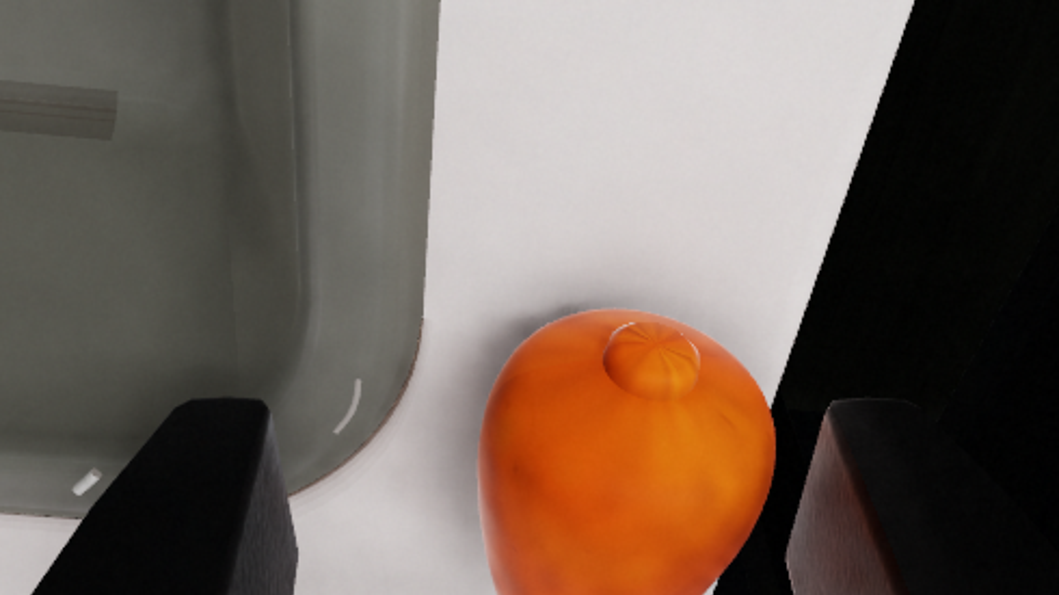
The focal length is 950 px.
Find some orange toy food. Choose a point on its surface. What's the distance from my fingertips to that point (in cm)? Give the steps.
Where the fingertips would meet: pixel (544, 470), depth ≈ 10.3 cm
Orange toy food: pixel (619, 464), depth ≈ 8.9 cm
Ahead = object depth - fingertip depth = 8.9 - 10.3 = -1.4 cm
Right of the fingertips ≈ 0.6 cm
Down from the fingertips ≈ -0.3 cm
Straight-line distance = sqrt(ahead^2 + right^2 + down^2) = sqrt((-1.4)^2 + 0.6^2 + (-0.3)^2) = 1.6 cm
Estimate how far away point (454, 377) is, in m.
0.121
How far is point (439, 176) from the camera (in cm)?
10.4
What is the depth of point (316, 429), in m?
0.121
